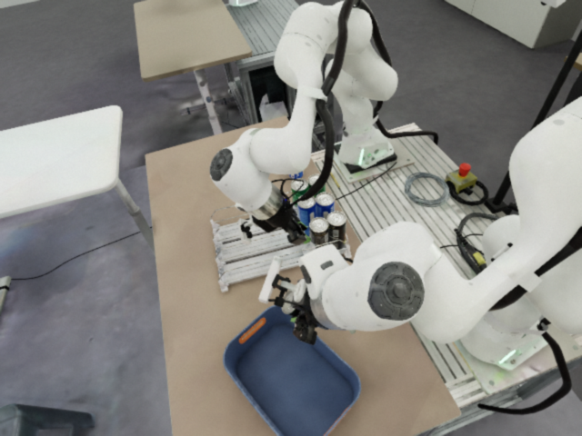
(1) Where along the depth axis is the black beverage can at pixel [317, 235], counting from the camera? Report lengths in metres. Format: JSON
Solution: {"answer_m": 0.95}
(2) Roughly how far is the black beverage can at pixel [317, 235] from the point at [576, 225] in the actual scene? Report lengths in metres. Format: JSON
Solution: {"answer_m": 0.58}
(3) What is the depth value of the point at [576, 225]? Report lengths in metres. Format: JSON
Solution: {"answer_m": 0.43}
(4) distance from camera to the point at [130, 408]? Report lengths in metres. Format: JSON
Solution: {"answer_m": 1.66}
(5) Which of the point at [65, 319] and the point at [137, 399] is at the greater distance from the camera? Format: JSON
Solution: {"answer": "point at [65, 319]"}
